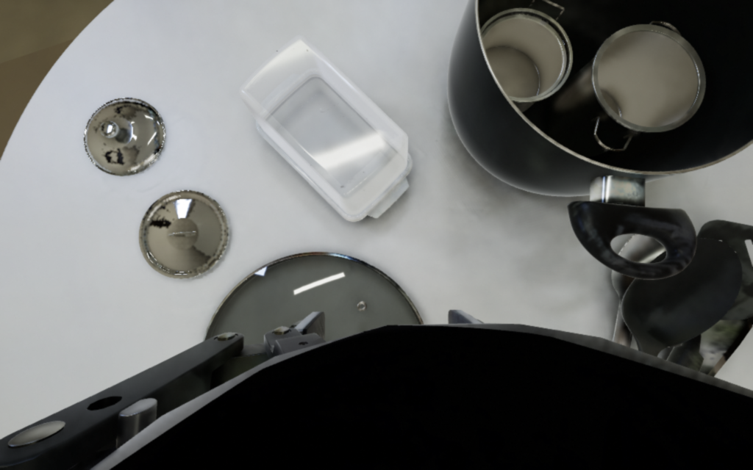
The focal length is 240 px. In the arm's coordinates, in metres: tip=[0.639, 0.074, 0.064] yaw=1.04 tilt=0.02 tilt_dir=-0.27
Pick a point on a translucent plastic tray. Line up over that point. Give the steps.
Translucent plastic tray: at (387, 195)
Going straight down, the gripper lands at: (381, 293)
Offset right in the picture ≈ 0.007 m
Offset up in the picture ≈ 0.103 m
Picture right, in the arm's axes = (cos(yaw), sin(yaw)) = (cos(1.04), sin(1.04)) = (0.506, 0.862)
Picture up, in the arm's axes = (-sin(yaw), cos(yaw)) = (-0.862, 0.506)
Move = offset right * picture right + offset up * picture up = 0.007 * (0.506, 0.862) + 0.103 * (-0.862, 0.506) = (-0.085, 0.058) m
New position = tip + move = (0.639, 0.074) + (-0.085, 0.058) = (0.554, 0.132) m
Length of the move = sqrt((-0.085)^2 + 0.058^2) = 0.103 m
Lined up before the move (within 0.02 m)? 0.103 >= 0.02, so no
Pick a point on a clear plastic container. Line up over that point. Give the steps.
Clear plastic container: at (312, 106)
Going straight down, the gripper lands at: (381, 293)
Offset right in the picture ≈ -0.059 m
Offset up in the picture ≈ 0.165 m
Picture right, in the arm's axes = (cos(yaw), sin(yaw)) = (cos(1.04), sin(1.04)) = (0.506, 0.862)
Picture up, in the arm's axes = (-sin(yaw), cos(yaw)) = (-0.862, 0.506)
Move = offset right * picture right + offset up * picture up = -0.059 * (0.506, 0.862) + 0.165 * (-0.862, 0.506) = (-0.172, 0.033) m
New position = tip + move = (0.639, 0.074) + (-0.172, 0.033) = (0.467, 0.107) m
Length of the move = sqrt((-0.172)^2 + 0.033^2) = 0.175 m
Lined up before the move (within 0.02 m)? 0.175 >= 0.02, so no
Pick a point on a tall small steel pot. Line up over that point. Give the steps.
Tall small steel pot: at (649, 89)
Going straight down, the gripper lands at: (381, 293)
Offset right in the picture ≈ 0.275 m
Offset up in the picture ≈ 0.209 m
Picture right, in the arm's axes = (cos(yaw), sin(yaw)) = (cos(1.04), sin(1.04)) = (0.506, 0.862)
Picture up, in the arm's axes = (-sin(yaw), cos(yaw)) = (-0.862, 0.506)
Move = offset right * picture right + offset up * picture up = 0.275 * (0.506, 0.862) + 0.209 * (-0.862, 0.506) = (-0.041, 0.343) m
New position = tip + move = (0.639, 0.074) + (-0.041, 0.343) = (0.598, 0.417) m
Length of the move = sqrt((-0.041)^2 + 0.343^2) = 0.345 m
Lined up before the move (within 0.02 m)? 0.345 >= 0.02, so no
